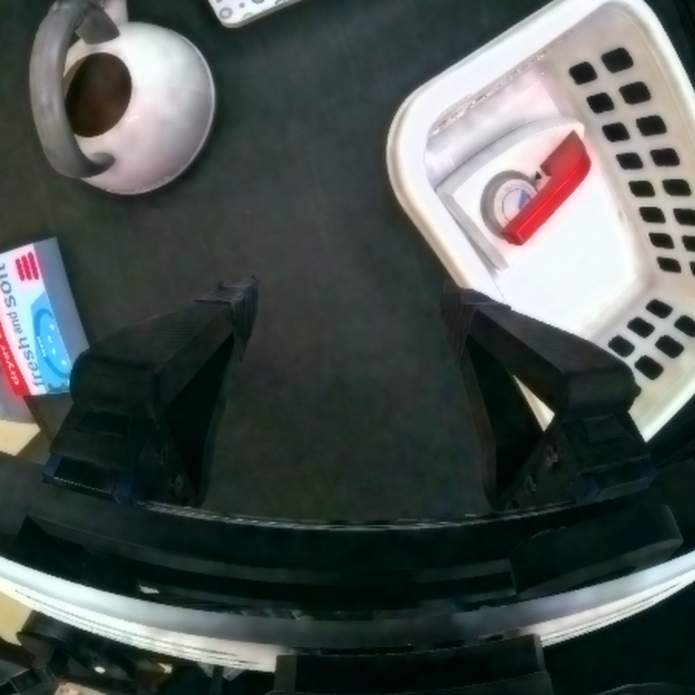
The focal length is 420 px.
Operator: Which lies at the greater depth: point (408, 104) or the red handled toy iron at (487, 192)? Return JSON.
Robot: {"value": "red handled toy iron at (487, 192)"}
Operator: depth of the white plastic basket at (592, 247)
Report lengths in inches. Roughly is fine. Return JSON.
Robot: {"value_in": 12}
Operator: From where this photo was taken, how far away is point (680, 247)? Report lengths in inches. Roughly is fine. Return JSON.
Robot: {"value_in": 10}
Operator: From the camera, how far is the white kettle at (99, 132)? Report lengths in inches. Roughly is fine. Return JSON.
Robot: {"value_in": 9}
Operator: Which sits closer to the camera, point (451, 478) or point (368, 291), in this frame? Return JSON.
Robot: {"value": "point (368, 291)"}
